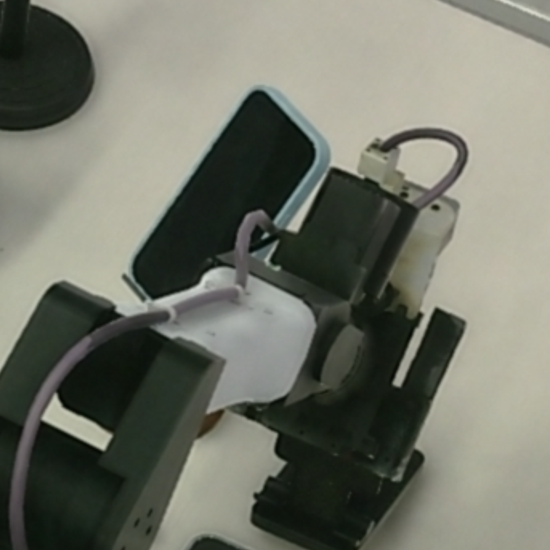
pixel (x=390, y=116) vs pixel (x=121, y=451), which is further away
Pixel (x=390, y=116)

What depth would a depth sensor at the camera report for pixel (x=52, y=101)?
2.65m

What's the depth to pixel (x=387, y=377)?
2.30m

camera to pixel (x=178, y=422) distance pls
1.91m

